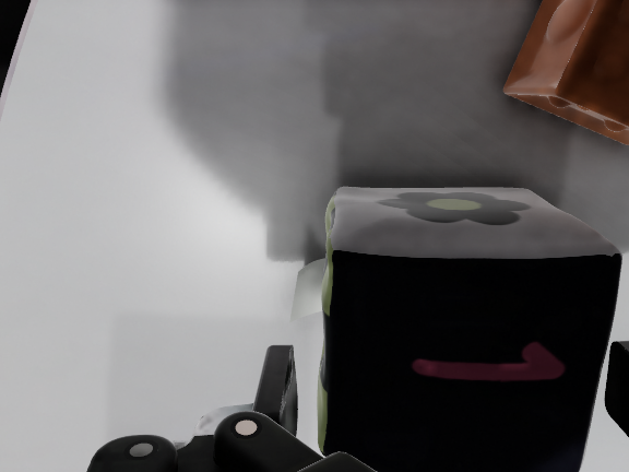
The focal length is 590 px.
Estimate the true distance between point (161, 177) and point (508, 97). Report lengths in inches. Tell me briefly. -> roughly 5.2 in
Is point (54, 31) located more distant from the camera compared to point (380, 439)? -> yes
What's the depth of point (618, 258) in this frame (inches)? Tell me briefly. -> 5.8 in or so.
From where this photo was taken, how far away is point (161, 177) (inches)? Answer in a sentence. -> Its depth is about 8.8 in.
